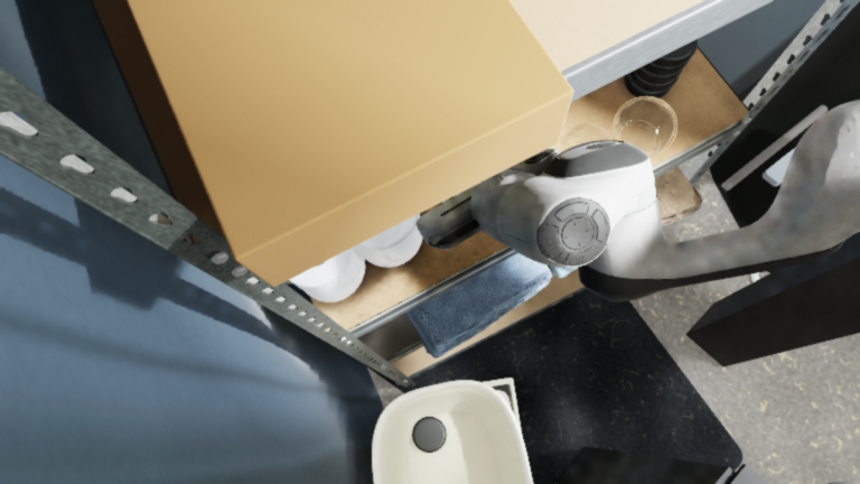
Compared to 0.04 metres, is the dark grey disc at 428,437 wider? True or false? true
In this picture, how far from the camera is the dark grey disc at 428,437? about 1.302 metres
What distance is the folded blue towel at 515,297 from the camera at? about 1.042 metres
